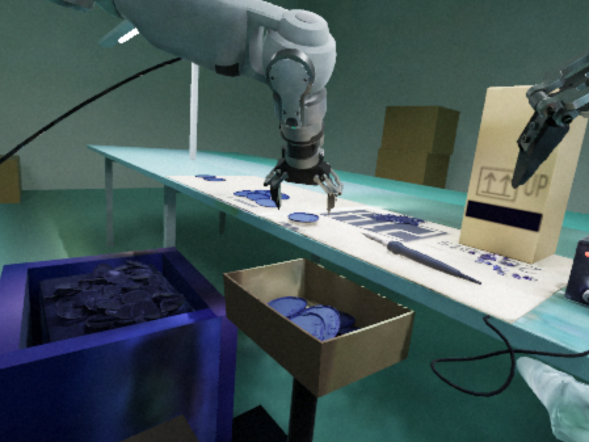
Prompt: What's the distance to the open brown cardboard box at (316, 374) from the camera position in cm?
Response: 39.1

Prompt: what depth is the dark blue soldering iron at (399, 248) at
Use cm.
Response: 55.1

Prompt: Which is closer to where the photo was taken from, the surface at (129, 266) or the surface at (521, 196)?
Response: surface at (521, 196)

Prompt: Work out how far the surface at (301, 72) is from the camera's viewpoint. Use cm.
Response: 39.5

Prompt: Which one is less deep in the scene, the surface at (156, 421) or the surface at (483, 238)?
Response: surface at (483, 238)

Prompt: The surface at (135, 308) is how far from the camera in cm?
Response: 95.5

